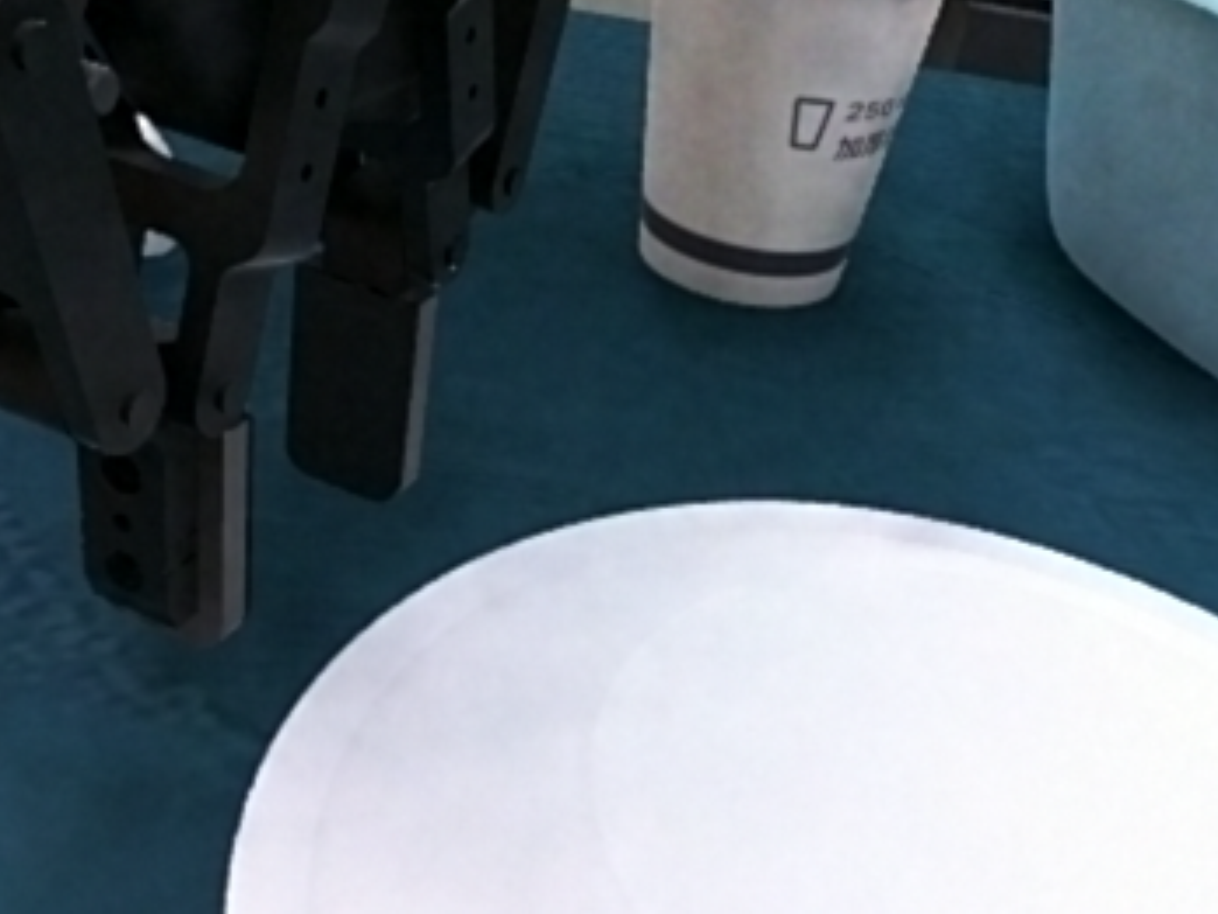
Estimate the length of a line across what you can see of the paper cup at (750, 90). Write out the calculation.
Real size ≈ 6.1 cm
Endpoints: (648, 88), (906, 94)
Size in the image = √((906 - 648)² + (94 - 88)²) = 258 px
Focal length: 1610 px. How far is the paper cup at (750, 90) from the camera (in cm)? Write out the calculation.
Depth = focal length × real size / size in the image = 1610 × 6.1 / 258 = 38.1 cm
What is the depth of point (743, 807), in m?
0.216
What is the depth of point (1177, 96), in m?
0.363
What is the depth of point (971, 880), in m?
0.212
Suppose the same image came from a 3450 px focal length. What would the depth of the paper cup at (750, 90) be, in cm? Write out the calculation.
Depth = focal length × real size / size in the image = 3450 × 6.1 / 258 = 81.6 cm
